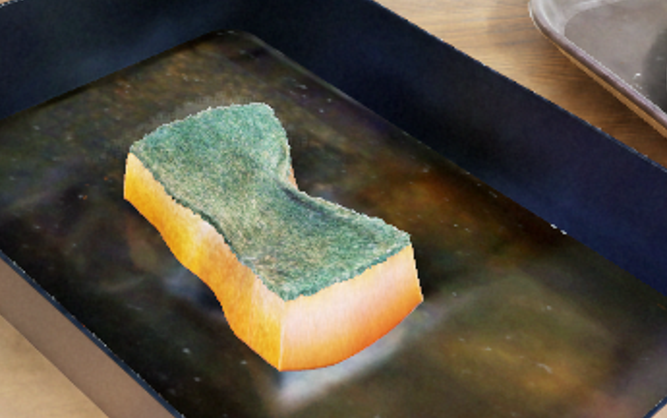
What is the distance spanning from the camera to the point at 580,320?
379mm

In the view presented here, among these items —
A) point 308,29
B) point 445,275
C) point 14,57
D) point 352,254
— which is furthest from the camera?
point 308,29

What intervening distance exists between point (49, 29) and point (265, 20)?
92mm

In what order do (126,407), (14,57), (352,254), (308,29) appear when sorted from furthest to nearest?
(308,29) → (14,57) → (352,254) → (126,407)

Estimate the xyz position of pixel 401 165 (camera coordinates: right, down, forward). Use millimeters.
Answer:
(25, -16, 434)

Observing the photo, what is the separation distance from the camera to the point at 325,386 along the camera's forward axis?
0.349 meters

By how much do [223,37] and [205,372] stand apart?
18.5 cm

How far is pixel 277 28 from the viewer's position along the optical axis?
48.3 centimetres

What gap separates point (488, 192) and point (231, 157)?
0.099m

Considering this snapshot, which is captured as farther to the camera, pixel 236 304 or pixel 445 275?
pixel 445 275

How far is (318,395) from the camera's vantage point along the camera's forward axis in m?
0.346

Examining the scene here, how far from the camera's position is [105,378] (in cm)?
31.2

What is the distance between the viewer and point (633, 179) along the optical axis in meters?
0.388

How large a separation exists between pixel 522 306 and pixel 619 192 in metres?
0.052

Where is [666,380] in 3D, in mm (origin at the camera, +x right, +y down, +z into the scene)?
(104, 53, 362)

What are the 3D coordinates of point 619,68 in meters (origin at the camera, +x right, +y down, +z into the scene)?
(0.123, -0.060, 0.502)

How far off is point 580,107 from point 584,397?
0.164 metres

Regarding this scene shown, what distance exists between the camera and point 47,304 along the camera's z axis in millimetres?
313

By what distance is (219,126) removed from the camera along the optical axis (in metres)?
0.395

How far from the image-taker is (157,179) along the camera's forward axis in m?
0.380

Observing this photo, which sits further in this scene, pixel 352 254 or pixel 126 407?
pixel 352 254

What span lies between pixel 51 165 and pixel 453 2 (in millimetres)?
212

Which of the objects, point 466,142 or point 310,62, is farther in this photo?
point 310,62
